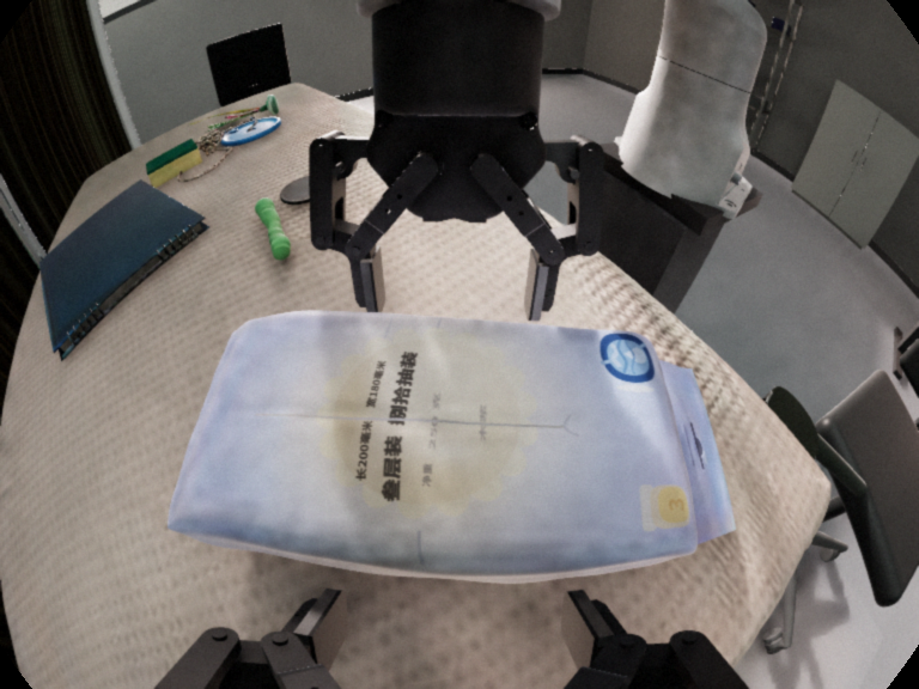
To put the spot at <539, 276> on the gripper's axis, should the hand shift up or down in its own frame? Up
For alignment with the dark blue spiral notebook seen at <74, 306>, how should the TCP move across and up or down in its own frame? Left 0.39m and up 0.16m
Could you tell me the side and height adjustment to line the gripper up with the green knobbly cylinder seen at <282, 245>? Left 0.14m and up 0.21m
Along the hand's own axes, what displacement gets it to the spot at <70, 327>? Left 0.37m, up 0.14m and forward 0.08m
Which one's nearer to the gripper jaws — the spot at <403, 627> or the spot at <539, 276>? The spot at <403, 627>
